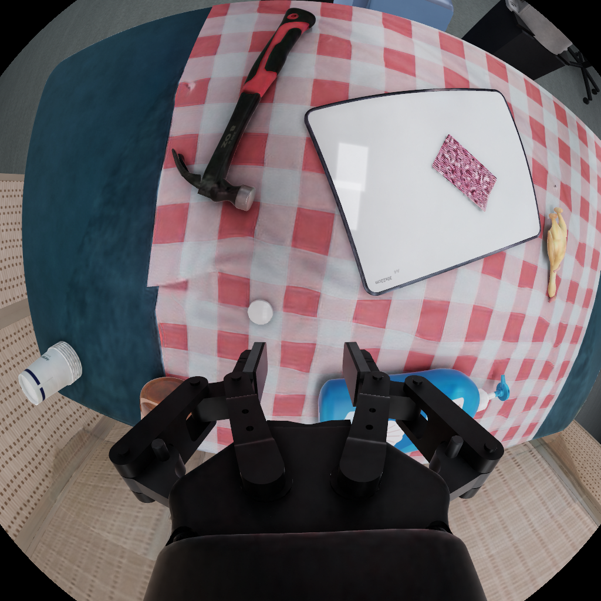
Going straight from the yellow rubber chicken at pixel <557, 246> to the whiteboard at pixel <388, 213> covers 28.5 cm.
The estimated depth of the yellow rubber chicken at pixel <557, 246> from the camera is 24.0 cm.
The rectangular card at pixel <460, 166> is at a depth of 24.1 cm.
